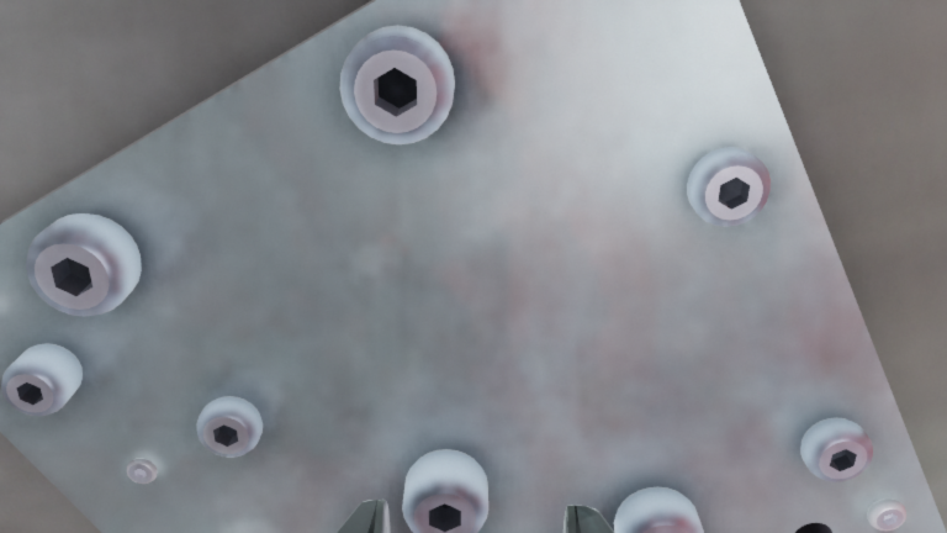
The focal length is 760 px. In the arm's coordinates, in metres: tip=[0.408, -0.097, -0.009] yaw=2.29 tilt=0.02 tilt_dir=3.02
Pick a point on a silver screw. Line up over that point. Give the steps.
Silver screw: at (453, 490)
Spot straight below the gripper: (471, 507)
Error right in the image ≈ -0.002 m
Error up in the image ≈ 0.003 m
Image right, in the arm's axes = (cos(yaw), sin(yaw)) = (cos(2.29), sin(2.29)) = (-0.659, 0.752)
Image up, in the arm's axes = (-sin(yaw), cos(yaw)) = (-0.752, -0.659)
Move = error right × image right + error up × image up = -0.002 × (-0.659, 0.752) + 0.003 × (-0.752, -0.659) = (-0.001, -0.003) m
Goal = tip + move = (0.408, -0.097) + (-0.001, -0.003) = (0.407, -0.100) m
Length of the move = √((-0.001)² + (-0.003)²) = 0.003 m
Already lined up (within 0.02 m)? 0.003 < 0.02, so yes
